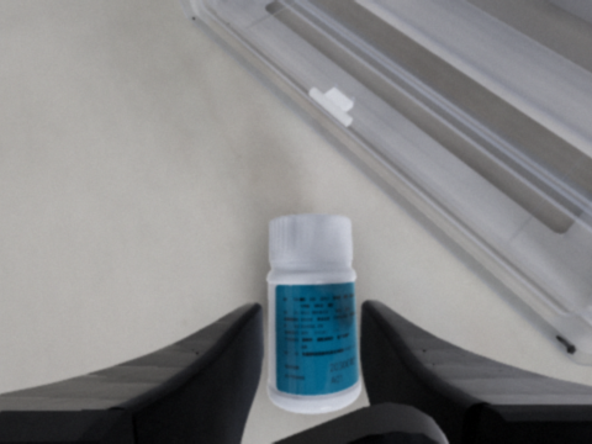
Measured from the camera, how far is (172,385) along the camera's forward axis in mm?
41

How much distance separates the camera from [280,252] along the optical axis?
111 mm

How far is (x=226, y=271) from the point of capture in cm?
15.9

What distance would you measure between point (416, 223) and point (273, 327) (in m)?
0.101

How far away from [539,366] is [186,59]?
0.292m

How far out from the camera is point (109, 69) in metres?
0.225

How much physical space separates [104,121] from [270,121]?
11.3cm

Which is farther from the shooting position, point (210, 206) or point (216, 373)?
point (210, 206)

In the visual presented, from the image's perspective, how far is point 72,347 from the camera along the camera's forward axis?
0.496ft

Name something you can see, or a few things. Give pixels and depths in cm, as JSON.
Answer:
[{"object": "white bottle", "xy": [304, 376], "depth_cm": 9.9}]

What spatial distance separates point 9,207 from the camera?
18.5 centimetres

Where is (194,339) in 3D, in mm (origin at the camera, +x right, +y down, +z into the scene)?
(-22, 26, 65)

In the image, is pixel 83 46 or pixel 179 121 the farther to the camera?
pixel 83 46

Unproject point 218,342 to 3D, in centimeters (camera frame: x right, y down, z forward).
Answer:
(-1.6, 2.6, 6.3)

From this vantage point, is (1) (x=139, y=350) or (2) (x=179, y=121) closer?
(1) (x=139, y=350)

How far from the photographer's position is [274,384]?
107mm

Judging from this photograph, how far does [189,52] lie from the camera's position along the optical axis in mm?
226

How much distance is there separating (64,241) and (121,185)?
4.3 cm
